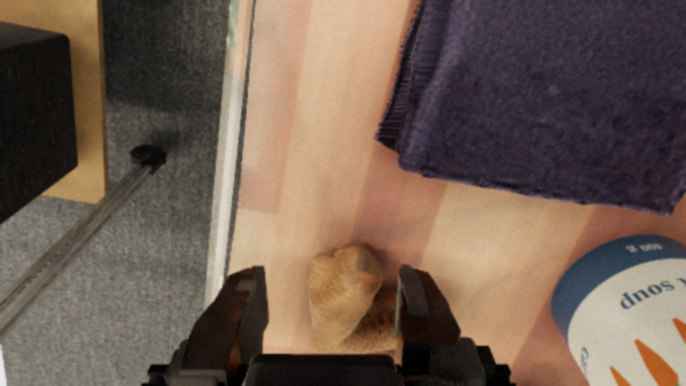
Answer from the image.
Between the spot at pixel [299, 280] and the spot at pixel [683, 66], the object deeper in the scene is the spot at pixel [299, 280].
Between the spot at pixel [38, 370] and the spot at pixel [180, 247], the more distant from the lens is the spot at pixel [38, 370].
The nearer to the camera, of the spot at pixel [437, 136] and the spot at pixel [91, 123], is the spot at pixel [437, 136].
